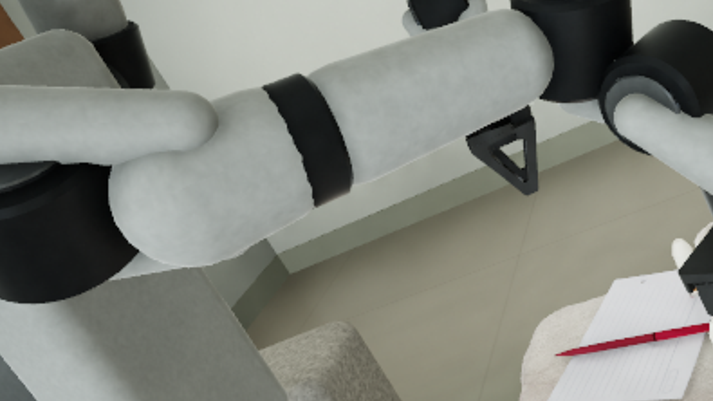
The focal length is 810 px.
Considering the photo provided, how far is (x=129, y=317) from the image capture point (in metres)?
0.699

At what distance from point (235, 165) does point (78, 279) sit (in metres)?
0.094

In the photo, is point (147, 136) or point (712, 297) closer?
point (147, 136)

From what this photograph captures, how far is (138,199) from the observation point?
36.1 centimetres

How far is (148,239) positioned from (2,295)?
8.2 cm

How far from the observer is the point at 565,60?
41.6cm

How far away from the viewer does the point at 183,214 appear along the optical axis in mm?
359

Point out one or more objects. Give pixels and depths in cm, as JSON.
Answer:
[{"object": "white lined paper", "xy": [672, 371], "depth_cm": 65.7}]

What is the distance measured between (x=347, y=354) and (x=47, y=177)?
1408 millimetres

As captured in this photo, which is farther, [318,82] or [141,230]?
[318,82]

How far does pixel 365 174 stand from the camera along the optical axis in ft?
1.302

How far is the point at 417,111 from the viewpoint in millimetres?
389

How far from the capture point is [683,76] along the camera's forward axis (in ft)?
1.243

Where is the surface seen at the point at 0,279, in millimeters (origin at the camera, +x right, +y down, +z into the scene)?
(-157, 35, 384)

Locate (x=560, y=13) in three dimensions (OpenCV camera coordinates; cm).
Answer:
(10.3, -9.4, 40.3)

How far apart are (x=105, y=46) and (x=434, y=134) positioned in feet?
1.545

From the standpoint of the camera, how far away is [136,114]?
1.174ft
